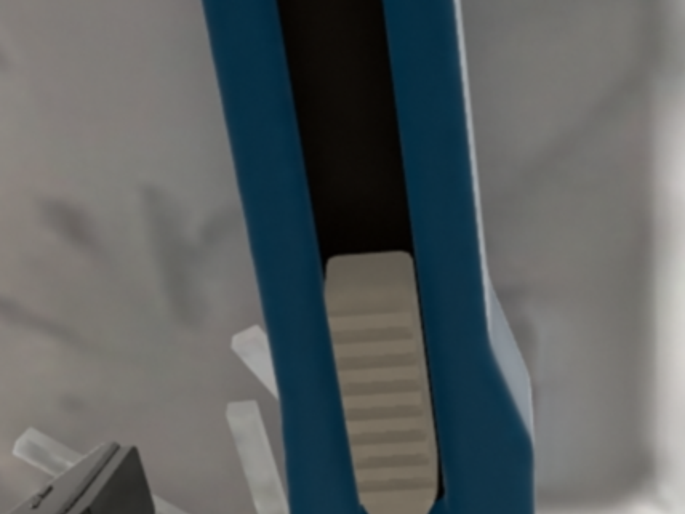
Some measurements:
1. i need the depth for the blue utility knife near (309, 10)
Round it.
~14 centimetres.
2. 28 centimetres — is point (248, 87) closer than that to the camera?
Yes.
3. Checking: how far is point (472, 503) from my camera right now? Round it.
~17 centimetres.
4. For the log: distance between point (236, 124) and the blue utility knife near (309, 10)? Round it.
~1 centimetre.
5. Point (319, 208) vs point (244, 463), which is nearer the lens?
Point (319, 208).
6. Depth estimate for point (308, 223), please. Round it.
~15 centimetres.
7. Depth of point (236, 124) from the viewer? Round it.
~14 centimetres.
